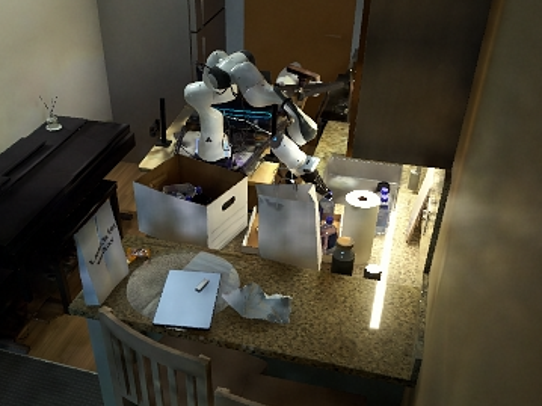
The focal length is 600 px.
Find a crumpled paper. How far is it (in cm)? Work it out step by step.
Pixel: (242, 298)
Opposite edges: (220, 295), (291, 307)
Size in the image = sqrt((291 - 220)^2 + (307 - 295)^2) = 72 px
Actual size ≈ 24.5 cm
Distance from the camera = focal length * actual size / size in the image = 600 * 24.5 / 72 = 204.2 cm
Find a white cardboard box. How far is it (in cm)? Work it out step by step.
Pixel: (154, 209)
Opposite edges: (134, 191), (247, 210)
Size in the image = sqrt((247 - 134)^2 + (210 - 191)^2) = 115 px
Actual size ≈ 50.1 cm
Distance from the camera = focal length * actual size / size in the image = 600 * 50.1 / 115 = 261.4 cm
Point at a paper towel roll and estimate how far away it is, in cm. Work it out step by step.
Pixel: (364, 210)
Opposite edges: (342, 224), (375, 229)
Size in the image = sqrt((375 - 342)^2 + (229 - 224)^2) = 33 px
Actual size ≈ 12.9 cm
Distance from the camera = focal length * actual size / size in the image = 600 * 12.9 / 33 = 234.5 cm
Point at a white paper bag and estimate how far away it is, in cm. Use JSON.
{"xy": [100, 233], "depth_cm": 214.3}
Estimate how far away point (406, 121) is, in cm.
189.2
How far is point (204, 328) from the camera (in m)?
2.035
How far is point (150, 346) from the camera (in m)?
1.852
